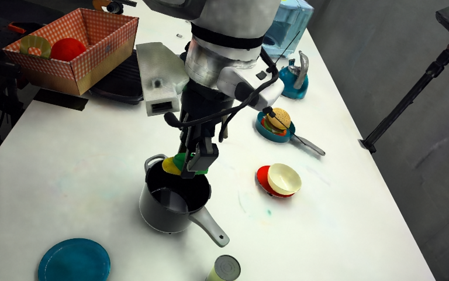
- Find the true width of the cream bowl.
- 8.1 centimetres
- How long would a straight line from the toy corn cob at (175, 168) to the red checkered basket at (73, 76) be?
- 35.4 centimetres
- Compare the depth of the red checkered basket at (73, 76) and the blue kettle at (300, 84). Which is farther?
- the blue kettle
- I'd like to know the distance between the blue kettle at (300, 84) and the cream bowl at (292, 183).
- 42.4 centimetres
- Which is at less depth: the toy corn cob at (175, 168) or the cream bowl?
- the toy corn cob
